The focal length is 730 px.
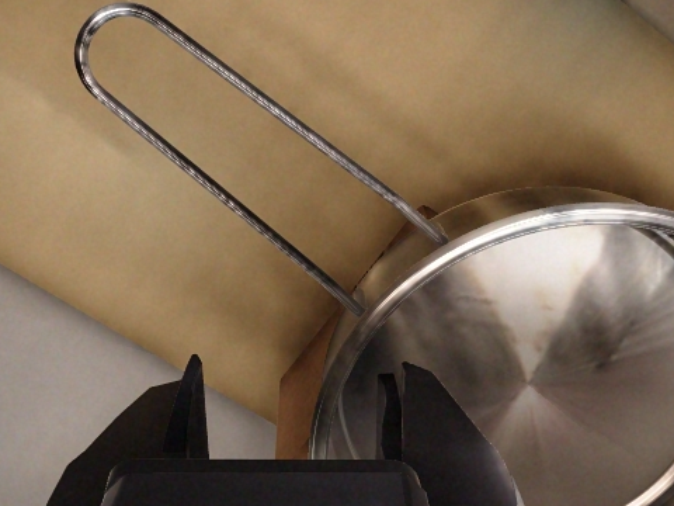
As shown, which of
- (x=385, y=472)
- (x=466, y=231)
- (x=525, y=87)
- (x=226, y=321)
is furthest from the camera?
(x=226, y=321)

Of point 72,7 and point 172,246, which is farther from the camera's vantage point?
point 172,246

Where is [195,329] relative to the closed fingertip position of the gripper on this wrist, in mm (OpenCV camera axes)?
(-31, -10, 69)

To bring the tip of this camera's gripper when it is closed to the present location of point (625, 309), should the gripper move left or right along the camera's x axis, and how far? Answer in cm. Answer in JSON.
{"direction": "right", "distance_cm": 7.1}

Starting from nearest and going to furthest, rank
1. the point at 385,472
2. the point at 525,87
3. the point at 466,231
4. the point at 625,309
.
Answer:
the point at 385,472 → the point at 466,231 → the point at 625,309 → the point at 525,87

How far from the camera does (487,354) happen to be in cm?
16.3

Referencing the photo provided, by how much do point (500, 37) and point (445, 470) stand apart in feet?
0.382

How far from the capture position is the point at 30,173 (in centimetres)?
18.7

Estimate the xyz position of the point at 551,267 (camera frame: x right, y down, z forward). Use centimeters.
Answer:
(4.6, 0.3, 15.7)

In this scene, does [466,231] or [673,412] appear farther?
[673,412]

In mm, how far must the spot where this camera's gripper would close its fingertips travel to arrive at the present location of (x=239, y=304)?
71

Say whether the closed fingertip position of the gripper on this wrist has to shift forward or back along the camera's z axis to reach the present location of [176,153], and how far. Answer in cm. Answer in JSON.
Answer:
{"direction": "back", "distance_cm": 1.9}

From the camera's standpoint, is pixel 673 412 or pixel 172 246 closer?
pixel 673 412

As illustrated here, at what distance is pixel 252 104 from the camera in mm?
182

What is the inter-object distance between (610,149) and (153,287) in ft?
0.413

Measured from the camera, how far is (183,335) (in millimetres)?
206

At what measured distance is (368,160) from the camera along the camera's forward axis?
18.8 centimetres

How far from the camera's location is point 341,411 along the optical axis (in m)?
0.166

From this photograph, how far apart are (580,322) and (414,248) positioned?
46 millimetres

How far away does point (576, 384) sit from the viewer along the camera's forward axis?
166mm

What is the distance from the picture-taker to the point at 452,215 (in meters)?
0.144

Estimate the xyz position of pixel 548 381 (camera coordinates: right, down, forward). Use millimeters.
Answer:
(47, 29, 166)

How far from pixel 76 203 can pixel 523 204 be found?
0.116 meters

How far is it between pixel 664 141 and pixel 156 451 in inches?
5.89

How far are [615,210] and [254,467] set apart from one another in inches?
3.25

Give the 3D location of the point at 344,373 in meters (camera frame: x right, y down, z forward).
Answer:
(0.001, 0.021, 0.130)

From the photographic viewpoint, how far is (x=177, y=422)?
11.0cm
